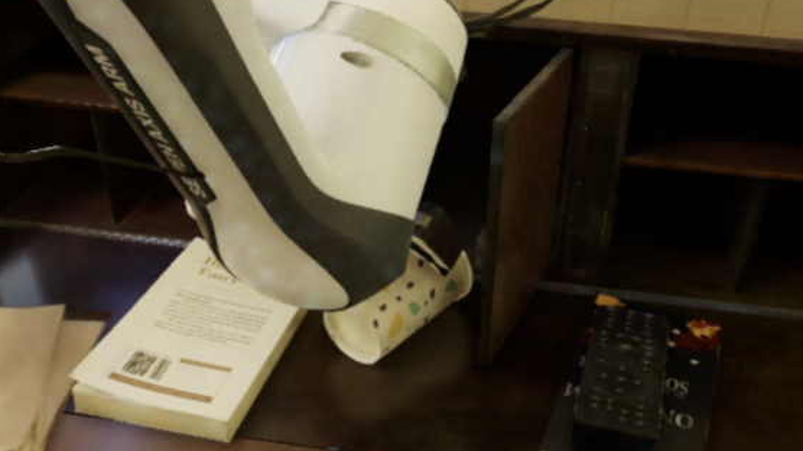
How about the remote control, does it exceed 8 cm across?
No
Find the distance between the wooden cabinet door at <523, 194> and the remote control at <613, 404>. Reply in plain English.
In the real scene, the wooden cabinet door at <523, 194> and the remote control at <613, 404> are separated by 17.2 cm, point to point.
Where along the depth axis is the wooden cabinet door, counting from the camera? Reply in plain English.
The range from the camera to the wooden cabinet door is 65.2 cm.
